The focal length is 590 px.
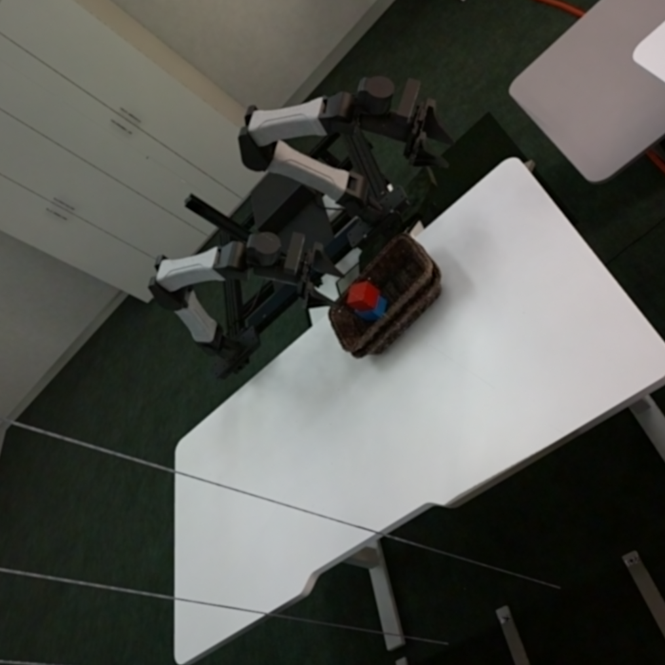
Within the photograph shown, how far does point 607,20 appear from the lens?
1.778 metres

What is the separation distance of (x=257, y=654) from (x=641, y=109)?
7.685 ft

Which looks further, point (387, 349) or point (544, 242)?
point (387, 349)

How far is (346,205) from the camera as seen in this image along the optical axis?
1502 millimetres

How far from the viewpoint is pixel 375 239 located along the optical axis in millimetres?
2095

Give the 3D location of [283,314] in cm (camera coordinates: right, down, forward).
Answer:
(-27.4, -9.9, 330.2)

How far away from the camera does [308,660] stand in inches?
86.33

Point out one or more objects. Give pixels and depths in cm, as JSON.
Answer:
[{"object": "red cube", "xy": [357, 304], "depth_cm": 139.8}, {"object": "dark brown wicker basket", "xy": [403, 323], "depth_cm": 141.0}]

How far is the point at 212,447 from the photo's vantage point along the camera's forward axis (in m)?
1.847

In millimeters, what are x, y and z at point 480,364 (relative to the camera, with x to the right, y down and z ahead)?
(311, 67, 1243)

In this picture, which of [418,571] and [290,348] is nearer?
[290,348]

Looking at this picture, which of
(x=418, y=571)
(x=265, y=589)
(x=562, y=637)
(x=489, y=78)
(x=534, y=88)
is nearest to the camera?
(x=265, y=589)

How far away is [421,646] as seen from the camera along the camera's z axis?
74.67 inches

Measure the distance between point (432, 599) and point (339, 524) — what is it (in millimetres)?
804

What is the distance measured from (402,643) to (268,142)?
1.595 m

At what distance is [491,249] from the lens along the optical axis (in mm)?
1357

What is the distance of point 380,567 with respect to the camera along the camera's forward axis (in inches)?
82.60

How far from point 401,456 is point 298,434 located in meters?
0.373
